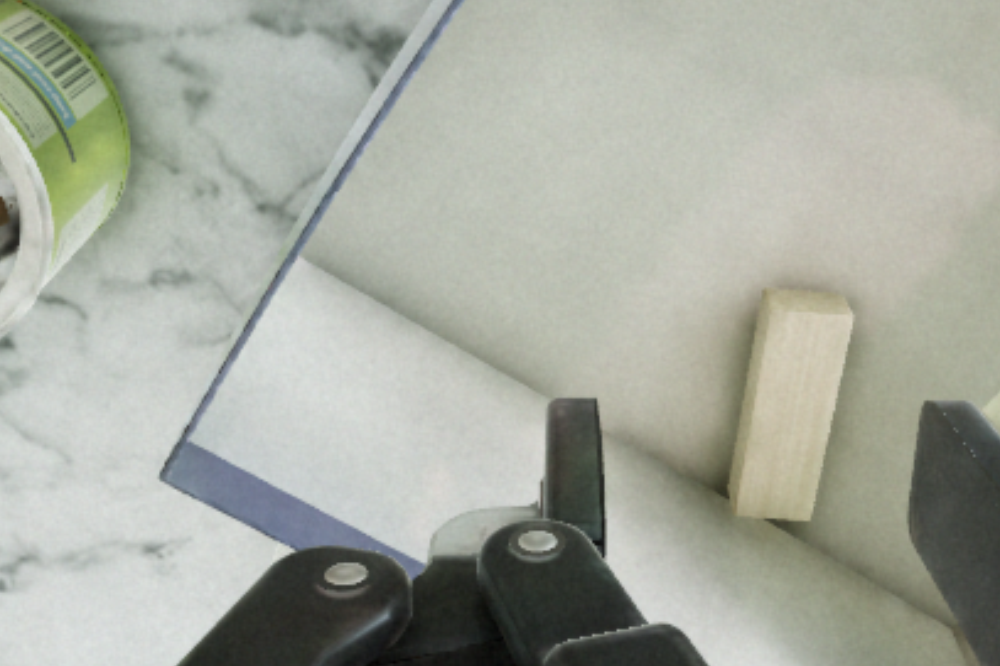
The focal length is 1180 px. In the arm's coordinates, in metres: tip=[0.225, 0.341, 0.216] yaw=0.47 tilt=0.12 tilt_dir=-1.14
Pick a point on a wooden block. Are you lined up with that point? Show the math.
Wooden block: pixel (802, 416)
Spot straight below the gripper: (658, 96)
Offset right in the picture ≈ 0.048 m
Offset up in the picture ≈ -0.094 m
Picture right, in the arm's axes = (cos(yaw), sin(yaw)) = (cos(0.47), sin(0.47)) = (0.892, 0.453)
Picture up, in the arm's axes = (-sin(yaw), cos(yaw)) = (-0.453, 0.892)
Move = offset right × picture right + offset up × picture up = 0.048 × (0.892, 0.453) + (-0.094) × (-0.453, 0.892) = (0.085, -0.062) m
New position = tip + move = (0.225, 0.341) + (0.085, -0.062) = (0.310, 0.279) m
Distance to move = √(0.085² + (-0.062)²) = 0.105 m
Lined up (within 0.02 m)? 0.105 ≥ 0.02, so no
